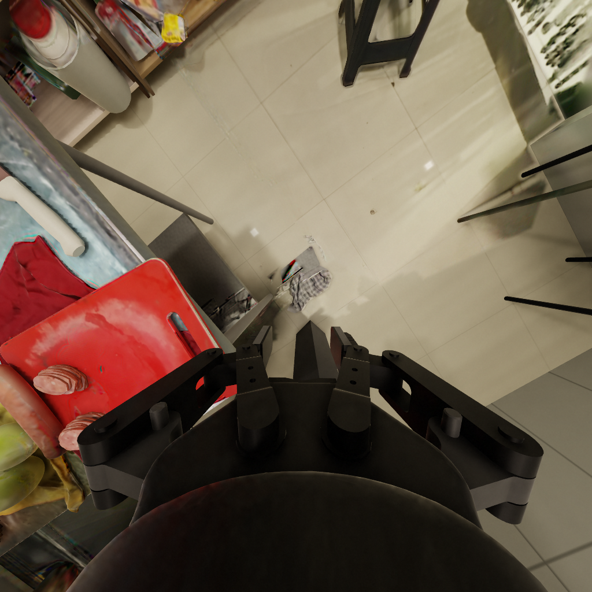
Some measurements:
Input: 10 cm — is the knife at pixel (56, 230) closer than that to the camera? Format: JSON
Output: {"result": false}
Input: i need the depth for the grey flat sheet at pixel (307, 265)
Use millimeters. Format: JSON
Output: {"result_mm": 1144}
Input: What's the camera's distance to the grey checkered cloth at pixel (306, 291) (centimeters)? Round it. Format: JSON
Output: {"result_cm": 118}
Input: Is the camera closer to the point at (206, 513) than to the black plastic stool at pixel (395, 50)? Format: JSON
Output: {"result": true}
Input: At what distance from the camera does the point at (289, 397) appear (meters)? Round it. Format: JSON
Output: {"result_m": 0.07}
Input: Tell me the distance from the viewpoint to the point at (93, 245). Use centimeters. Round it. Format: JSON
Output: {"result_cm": 29}
